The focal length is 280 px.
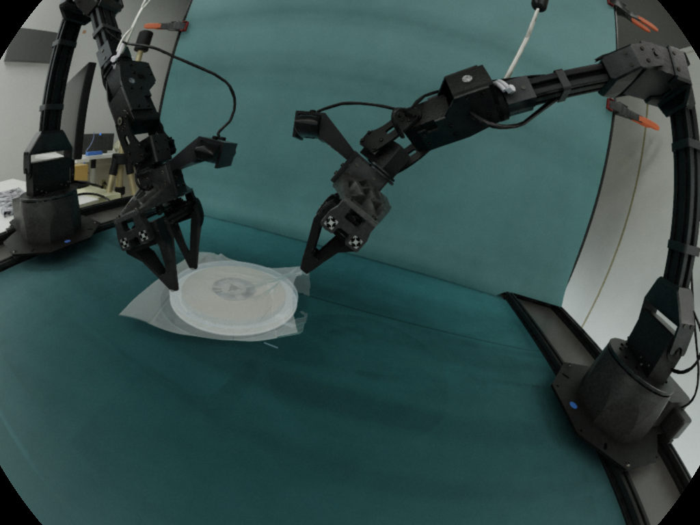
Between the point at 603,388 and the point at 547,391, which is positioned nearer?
the point at 603,388

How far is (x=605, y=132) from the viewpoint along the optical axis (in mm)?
425

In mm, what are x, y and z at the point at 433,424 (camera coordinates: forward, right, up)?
(227, 79, -154)

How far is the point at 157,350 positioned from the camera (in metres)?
0.23

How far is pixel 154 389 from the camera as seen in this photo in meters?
0.18

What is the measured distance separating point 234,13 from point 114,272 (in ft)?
2.27

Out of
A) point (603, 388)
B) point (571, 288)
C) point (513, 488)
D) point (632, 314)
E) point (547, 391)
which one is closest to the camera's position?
point (513, 488)

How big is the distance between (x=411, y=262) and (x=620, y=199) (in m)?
0.76

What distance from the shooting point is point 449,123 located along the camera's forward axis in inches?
10.16

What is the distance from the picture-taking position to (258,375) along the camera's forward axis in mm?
241

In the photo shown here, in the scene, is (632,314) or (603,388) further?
(632,314)

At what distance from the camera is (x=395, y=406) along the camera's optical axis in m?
0.24

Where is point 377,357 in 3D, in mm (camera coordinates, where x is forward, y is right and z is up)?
(311, 32, -110)

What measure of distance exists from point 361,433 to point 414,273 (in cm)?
43.2

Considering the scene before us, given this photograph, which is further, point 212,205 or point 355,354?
point 212,205

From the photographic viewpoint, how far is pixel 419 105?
273 mm

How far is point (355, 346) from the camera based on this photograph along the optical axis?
0.32 meters

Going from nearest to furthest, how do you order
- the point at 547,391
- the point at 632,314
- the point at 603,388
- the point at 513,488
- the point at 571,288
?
the point at 513,488
the point at 603,388
the point at 547,391
the point at 632,314
the point at 571,288

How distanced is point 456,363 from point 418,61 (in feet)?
1.90

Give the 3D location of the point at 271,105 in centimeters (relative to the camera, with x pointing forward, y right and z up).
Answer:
(55.5, -18.0, 36.1)

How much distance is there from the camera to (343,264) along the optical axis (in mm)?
558

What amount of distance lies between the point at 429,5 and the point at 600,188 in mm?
591

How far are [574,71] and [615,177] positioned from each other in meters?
0.80
